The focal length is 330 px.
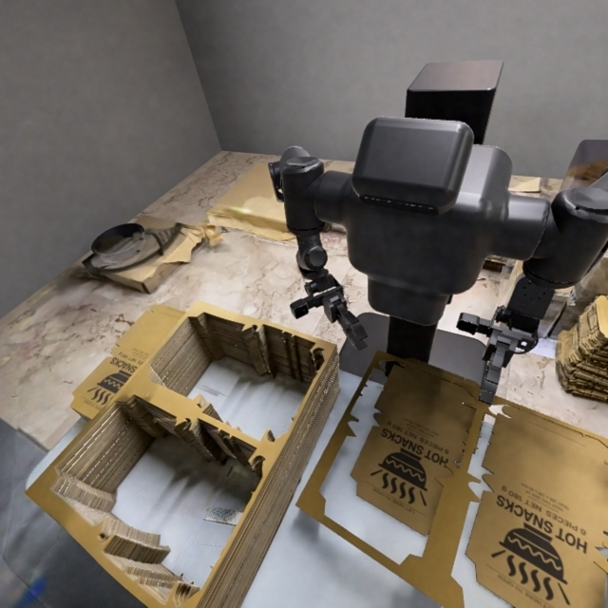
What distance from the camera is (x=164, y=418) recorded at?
0.733 metres

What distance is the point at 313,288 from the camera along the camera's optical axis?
104.1cm

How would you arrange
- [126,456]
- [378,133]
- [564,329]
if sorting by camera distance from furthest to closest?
1. [564,329]
2. [126,456]
3. [378,133]

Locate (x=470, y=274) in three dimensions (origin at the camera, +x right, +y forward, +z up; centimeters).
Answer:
(29.3, 58.4, 5.3)

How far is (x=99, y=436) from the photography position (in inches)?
27.72

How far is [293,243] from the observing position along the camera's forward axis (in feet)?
8.293

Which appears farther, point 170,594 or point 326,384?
point 326,384

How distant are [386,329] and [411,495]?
34.46 inches

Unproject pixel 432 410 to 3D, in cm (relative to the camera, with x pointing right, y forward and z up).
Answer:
(31.0, 80.2, -25.8)

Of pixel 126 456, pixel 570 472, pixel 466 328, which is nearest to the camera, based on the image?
pixel 570 472

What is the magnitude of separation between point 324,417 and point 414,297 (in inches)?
14.08

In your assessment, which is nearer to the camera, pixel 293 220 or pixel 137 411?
pixel 293 220

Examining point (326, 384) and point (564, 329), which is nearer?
point (326, 384)

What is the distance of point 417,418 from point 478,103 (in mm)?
660

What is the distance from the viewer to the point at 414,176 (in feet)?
1.438

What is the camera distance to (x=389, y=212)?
1.817ft

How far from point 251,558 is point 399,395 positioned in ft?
1.547

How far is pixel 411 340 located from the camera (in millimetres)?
1112

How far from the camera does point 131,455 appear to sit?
2.645 feet

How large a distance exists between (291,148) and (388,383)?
0.648m

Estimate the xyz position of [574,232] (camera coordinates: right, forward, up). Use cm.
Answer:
(38.7, 47.5, 10.3)

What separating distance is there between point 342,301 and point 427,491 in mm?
502

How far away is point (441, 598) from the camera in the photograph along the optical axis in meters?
0.526
